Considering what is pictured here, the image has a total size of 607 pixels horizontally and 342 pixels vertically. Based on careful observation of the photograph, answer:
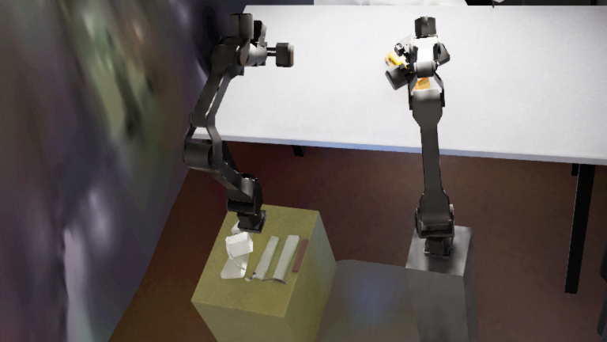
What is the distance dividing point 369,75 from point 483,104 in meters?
0.363

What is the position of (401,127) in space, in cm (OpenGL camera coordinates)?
(27.9, 12.2, -209.8)

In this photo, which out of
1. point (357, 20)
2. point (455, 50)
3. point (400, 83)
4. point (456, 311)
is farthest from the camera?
point (357, 20)

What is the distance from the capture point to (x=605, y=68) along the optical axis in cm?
207.6

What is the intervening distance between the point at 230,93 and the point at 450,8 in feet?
2.474

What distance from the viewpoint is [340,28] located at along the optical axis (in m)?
2.422

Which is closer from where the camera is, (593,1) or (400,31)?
(400,31)

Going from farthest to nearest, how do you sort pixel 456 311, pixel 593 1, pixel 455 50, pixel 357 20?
1. pixel 593 1
2. pixel 357 20
3. pixel 455 50
4. pixel 456 311

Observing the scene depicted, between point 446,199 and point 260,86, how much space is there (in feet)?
2.735

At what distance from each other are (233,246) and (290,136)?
1.177 ft

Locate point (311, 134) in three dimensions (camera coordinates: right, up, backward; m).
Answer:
(0.022, 0.107, -2.156)

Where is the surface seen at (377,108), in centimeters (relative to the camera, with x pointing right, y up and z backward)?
(21.6, 18.1, -216.3)

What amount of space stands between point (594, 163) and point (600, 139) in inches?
2.68

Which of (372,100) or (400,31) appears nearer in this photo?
(372,100)

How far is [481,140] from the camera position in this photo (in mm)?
2010

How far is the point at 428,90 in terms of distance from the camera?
1721mm

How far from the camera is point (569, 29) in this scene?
2.200m

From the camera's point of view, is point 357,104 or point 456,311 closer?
point 456,311

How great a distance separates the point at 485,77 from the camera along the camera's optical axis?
7.053 ft

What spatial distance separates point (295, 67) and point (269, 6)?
1.122ft

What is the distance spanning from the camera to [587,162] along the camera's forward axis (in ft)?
6.284

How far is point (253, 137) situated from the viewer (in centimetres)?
219.8

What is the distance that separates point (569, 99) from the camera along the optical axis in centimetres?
203.5
